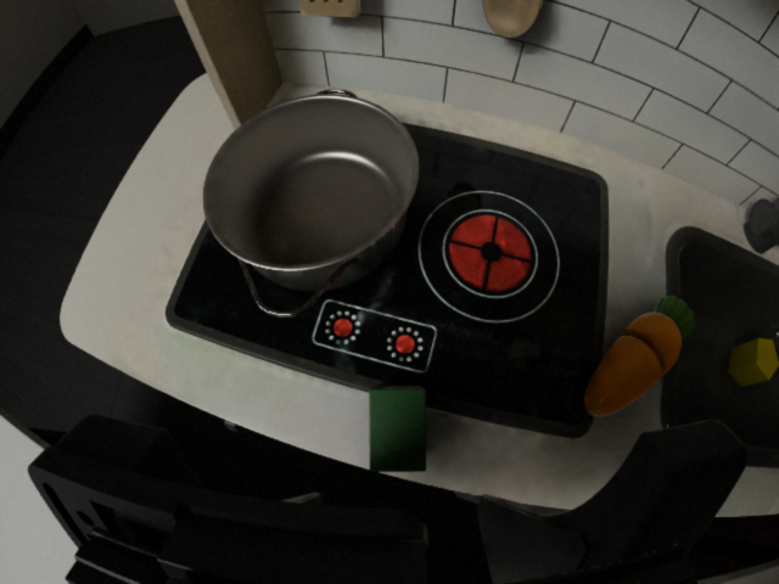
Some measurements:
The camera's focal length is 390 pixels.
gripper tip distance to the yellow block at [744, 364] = 33.1 centimetres
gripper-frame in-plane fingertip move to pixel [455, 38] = 3.6 centimetres to the right; 22.4 centimetres up
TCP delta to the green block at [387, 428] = 0.6 centimetres to the left; 1.8 centimetres up; 3.0 centimetres forward
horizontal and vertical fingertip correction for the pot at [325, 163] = 5.5 centimetres to the left; 13.2 centimetres up
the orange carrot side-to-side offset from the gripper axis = 12.2 centimetres to the right
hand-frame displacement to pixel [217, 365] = 11.3 centimetres to the left; 1.7 centimetres up; 8.1 centimetres forward
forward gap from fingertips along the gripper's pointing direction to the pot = 16.7 centimetres
